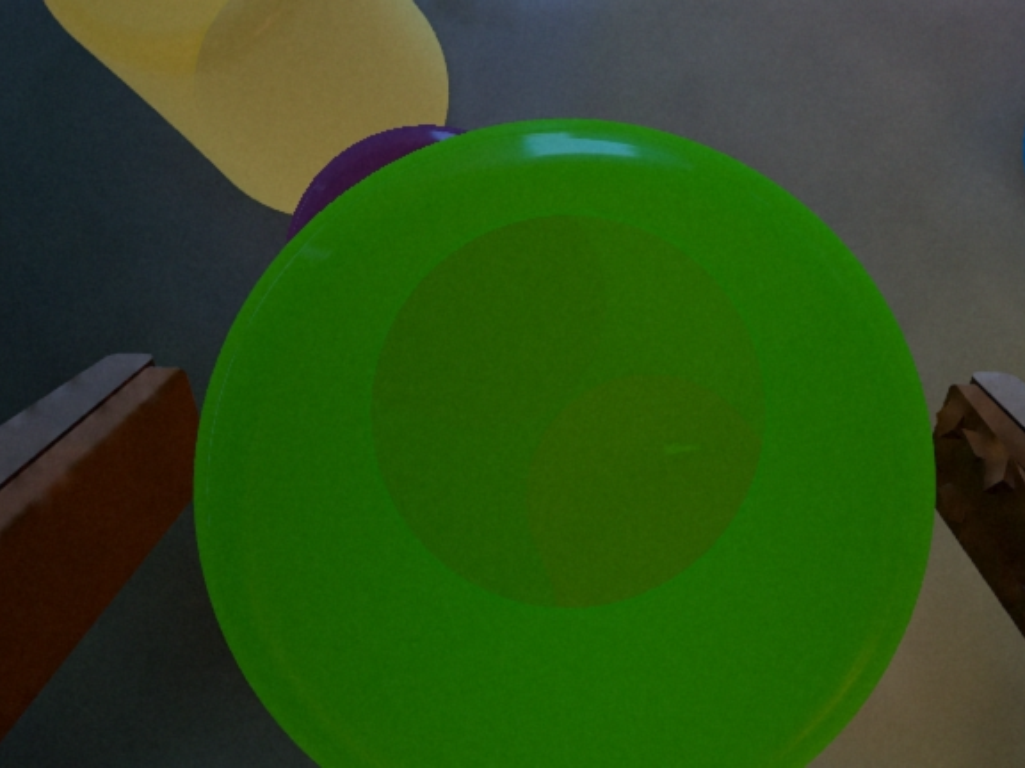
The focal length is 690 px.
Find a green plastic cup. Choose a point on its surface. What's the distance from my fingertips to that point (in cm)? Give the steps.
Where the fingertips would meet: at (566, 426), depth ≈ 6.8 cm
Green plastic cup: at (634, 445), depth ≈ 4.9 cm
Forward = object depth − fingertip depth = 4.9 − 6.8 = -1.9 cm
Right of the fingertips ≈ 0.6 cm
Down from the fingertips ≈ 0.0 cm
Total distance = √(forward² + right² + down²) = √((-1.9)² + 0.6² + 0.0²) = 2.0 cm
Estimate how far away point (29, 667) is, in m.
0.05
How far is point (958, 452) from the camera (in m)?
0.07
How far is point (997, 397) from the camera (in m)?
0.06
